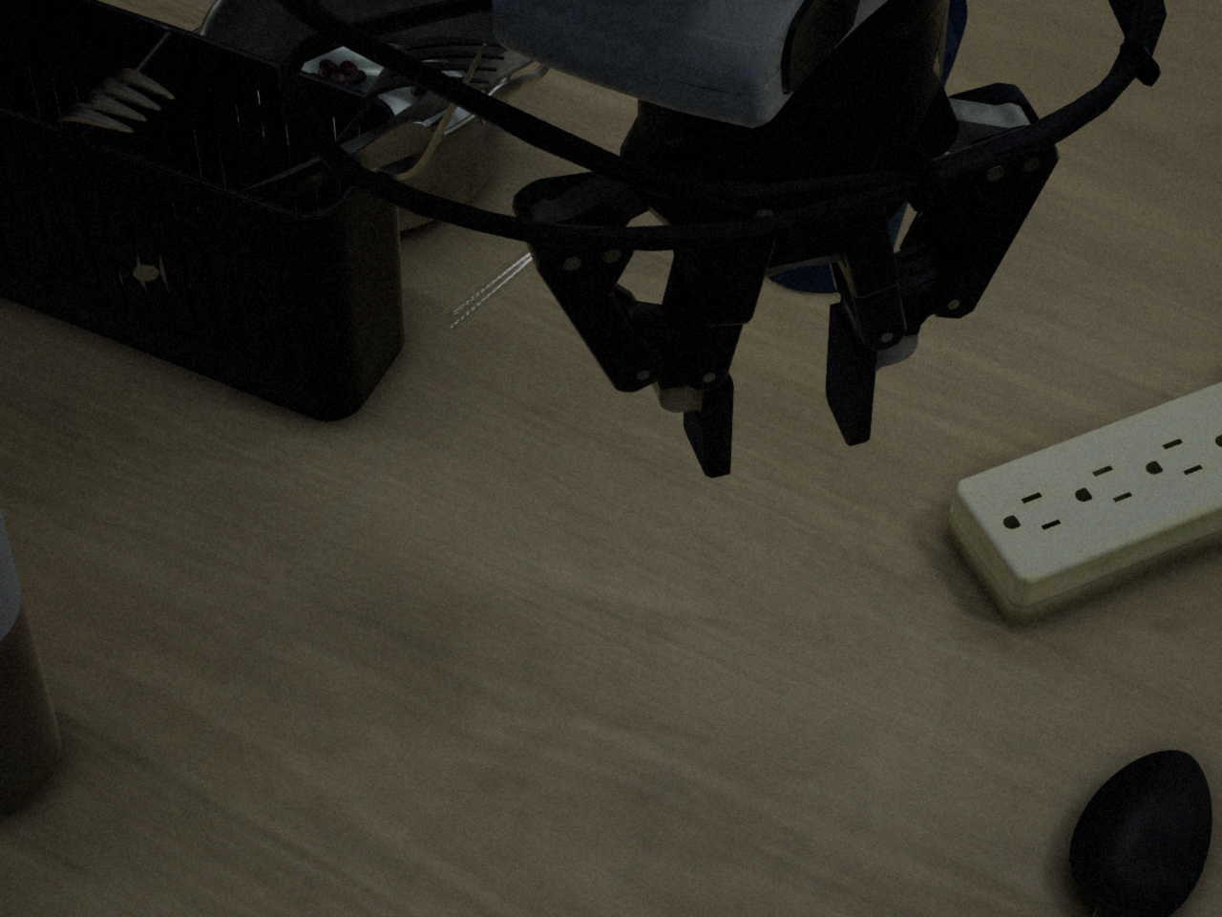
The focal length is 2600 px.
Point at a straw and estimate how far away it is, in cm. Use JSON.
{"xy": [462, 317], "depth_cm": 95.9}
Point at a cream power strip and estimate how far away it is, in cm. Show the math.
Location: (1062, 558)
Edge pixels: (1076, 436), (1130, 580)
Size in the image = √((1130 − 1076)² + (580 − 436)²) = 154 px
Real size ≈ 5.3 cm
Distance = focal length × real size ÷ size in the image = 2600 × 5.3 ÷ 154 = 89.5 cm
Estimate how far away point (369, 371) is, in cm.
93.4
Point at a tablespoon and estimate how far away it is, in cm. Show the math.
Location: (1169, 797)
Edge pixels: (1073, 833), (1211, 833)
Size in the image = 1211 − 1073 = 138 px
Real size ≈ 4.5 cm
Distance = focal length × real size ÷ size in the image = 2600 × 4.5 ÷ 138 = 84.8 cm
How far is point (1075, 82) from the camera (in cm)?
106.0
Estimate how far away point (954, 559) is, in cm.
90.4
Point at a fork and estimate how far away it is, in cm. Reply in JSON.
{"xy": [114, 85], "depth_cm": 84.8}
